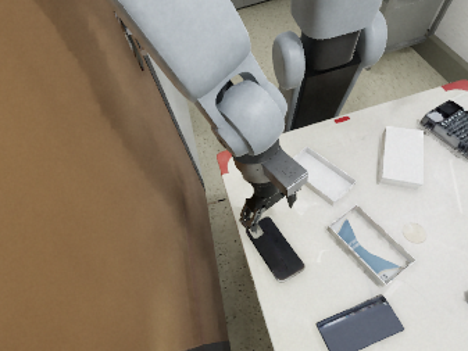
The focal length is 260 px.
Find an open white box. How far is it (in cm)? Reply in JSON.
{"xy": [321, 182], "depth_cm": 69.4}
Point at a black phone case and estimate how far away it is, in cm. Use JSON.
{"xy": [282, 261], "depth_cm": 60.8}
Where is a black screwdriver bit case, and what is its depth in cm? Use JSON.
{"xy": [464, 138], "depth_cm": 65.6}
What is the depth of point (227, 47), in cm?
28.0
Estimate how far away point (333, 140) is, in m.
0.75
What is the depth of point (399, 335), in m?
0.52
